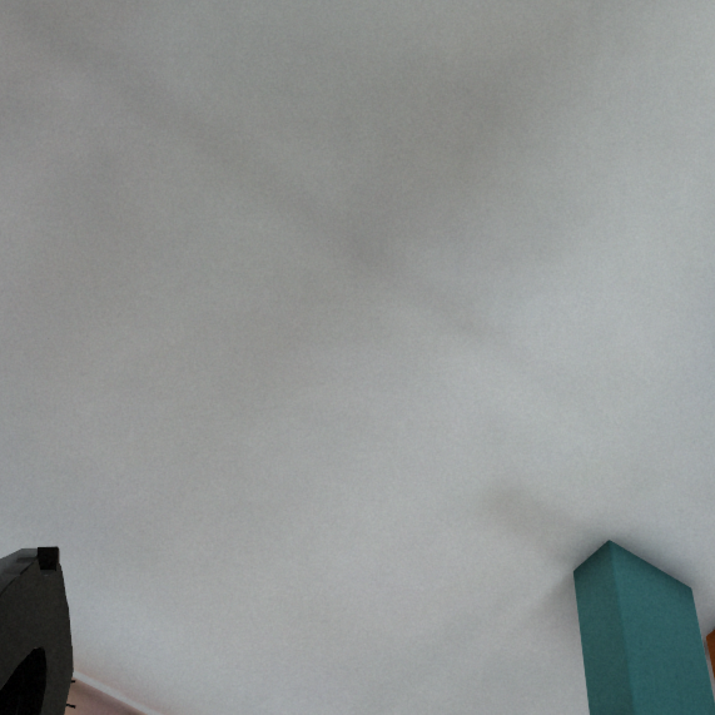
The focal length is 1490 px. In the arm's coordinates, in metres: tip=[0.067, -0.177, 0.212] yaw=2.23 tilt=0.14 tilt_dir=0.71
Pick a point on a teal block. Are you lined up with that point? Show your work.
Teal block: pixel (622, 678)
Going straight down, the gripper lands at: (445, 8)
Error right in the picture ≈ 0.041 m
Error up in the picture ≈ -0.144 m
Picture right, in the arm's axes = (cos(yaw), sin(yaw)) = (cos(2.23), sin(2.23)) = (-0.612, 0.790)
Picture up, in the arm's axes = (-sin(yaw), cos(yaw)) = (-0.790, -0.612)
Move = error right × picture right + error up × picture up = 0.041 × (-0.612, 0.790) + (-0.144) × (-0.790, -0.612) = (0.089, 0.121) m
Goal = tip + move = (0.067, -0.177) + (0.089, 0.121) = (0.156, -0.056) m
Distance to move = √(0.089² + 0.121²) = 0.150 m
Lined up (within 0.02 m)? 0.150 ≥ 0.02, so no
